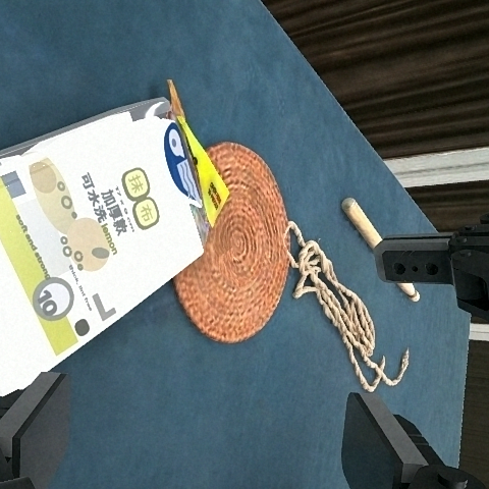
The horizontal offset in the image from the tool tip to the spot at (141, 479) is 1.9 inches to the left.
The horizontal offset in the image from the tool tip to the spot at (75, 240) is 2.8 inches to the left.
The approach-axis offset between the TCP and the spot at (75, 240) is 6.0 inches.
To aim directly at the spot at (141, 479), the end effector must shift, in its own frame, down.
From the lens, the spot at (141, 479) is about 14.3 inches away.
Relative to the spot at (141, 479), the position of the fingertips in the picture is higher.
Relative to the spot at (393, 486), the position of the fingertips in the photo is higher.
